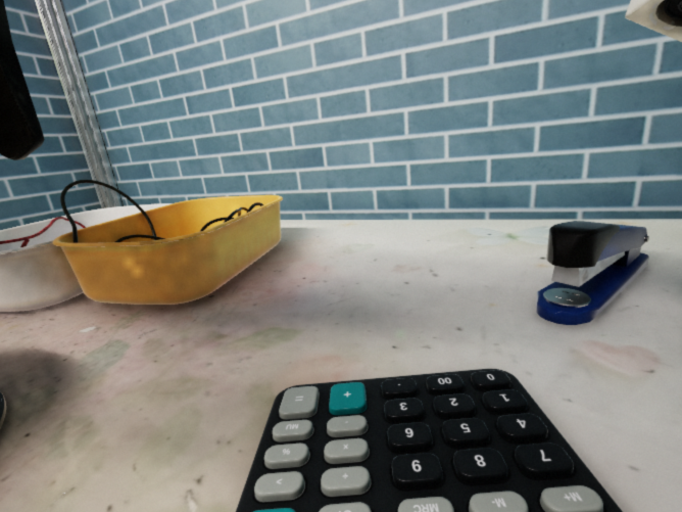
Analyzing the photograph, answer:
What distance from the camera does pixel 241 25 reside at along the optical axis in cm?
62.1

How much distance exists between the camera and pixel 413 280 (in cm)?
32.8

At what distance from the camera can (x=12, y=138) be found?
0.391 feet

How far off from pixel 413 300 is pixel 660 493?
0.180 m

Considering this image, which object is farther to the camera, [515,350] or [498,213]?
[498,213]

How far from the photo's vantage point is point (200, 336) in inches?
10.70

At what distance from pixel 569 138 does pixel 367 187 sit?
1.012 ft

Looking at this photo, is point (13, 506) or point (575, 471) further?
point (13, 506)

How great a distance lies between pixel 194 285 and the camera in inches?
12.78

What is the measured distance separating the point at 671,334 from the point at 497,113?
0.385m

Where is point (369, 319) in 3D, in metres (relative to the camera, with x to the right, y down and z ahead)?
(0.022, 0.048, 0.267)

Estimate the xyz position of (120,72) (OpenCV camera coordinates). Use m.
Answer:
(-0.479, -0.401, 0.779)

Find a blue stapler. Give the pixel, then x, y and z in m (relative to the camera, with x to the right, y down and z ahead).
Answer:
(599, 253), at (0.172, -0.001, 0.227)

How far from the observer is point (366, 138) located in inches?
23.22

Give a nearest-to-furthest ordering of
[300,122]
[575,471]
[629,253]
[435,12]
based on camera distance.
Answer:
[575,471], [629,253], [435,12], [300,122]

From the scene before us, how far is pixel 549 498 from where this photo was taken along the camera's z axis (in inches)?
4.12

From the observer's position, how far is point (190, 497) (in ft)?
0.477

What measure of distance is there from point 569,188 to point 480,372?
436 millimetres

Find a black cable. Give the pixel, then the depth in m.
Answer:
(68, 217), 0.364 m
